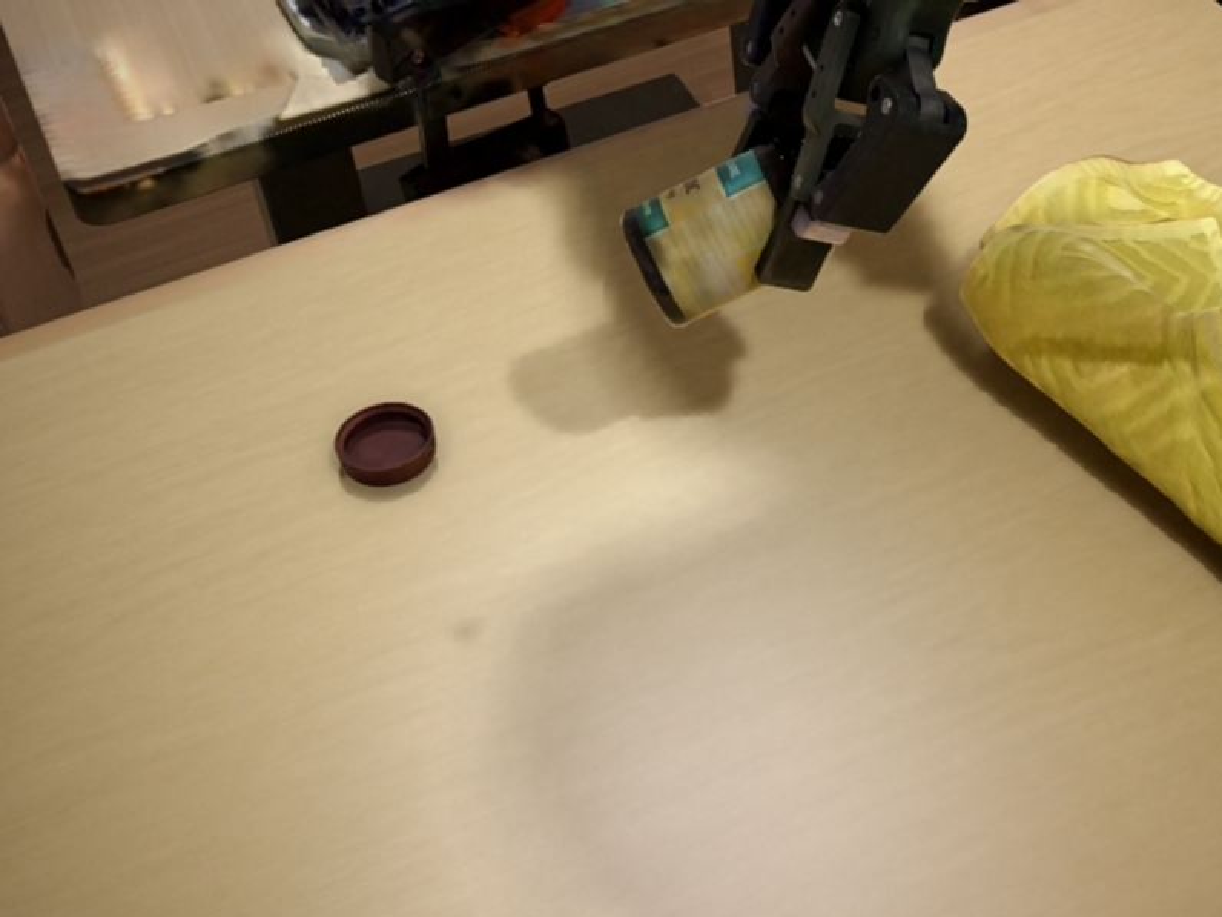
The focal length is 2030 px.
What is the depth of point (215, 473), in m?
0.853
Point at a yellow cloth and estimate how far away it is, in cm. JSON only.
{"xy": [1179, 295], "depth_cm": 83.1}
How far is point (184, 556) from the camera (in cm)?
82.0
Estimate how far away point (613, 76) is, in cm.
240.8
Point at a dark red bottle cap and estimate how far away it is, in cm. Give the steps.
Location: (378, 458)
Opposite edges: (334, 444), (435, 444)
Apparent size = 435 − 334 = 101 px
True size ≈ 4.2 cm
Depth = focal length × true size / apparent size = 2030 × 4.2 / 101 = 84.4 cm
